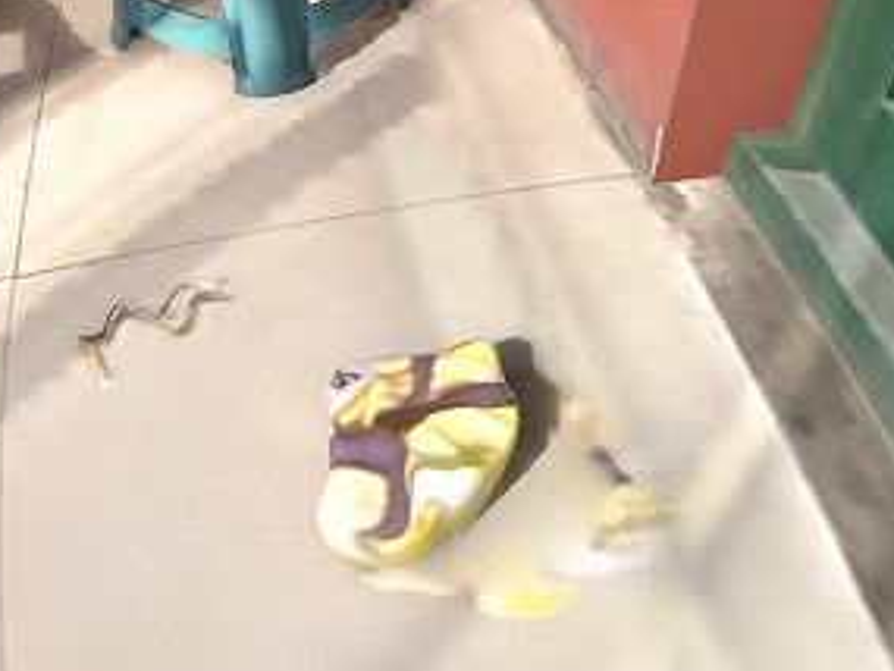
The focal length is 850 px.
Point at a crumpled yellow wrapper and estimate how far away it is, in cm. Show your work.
Position in the image: (412, 493)
Edges: (329, 443), (507, 460)
Span in the image = sqrt((507 - 329)^2 + (460 - 443)^2) = 179 px
Actual span ≈ 11.8 cm
Distance from the camera = focal length * actual span / span in the image = 850 * 11.8 / 179 = 56.0 cm
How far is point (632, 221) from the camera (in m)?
0.781
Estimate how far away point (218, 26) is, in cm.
81.3
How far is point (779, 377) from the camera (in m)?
0.682
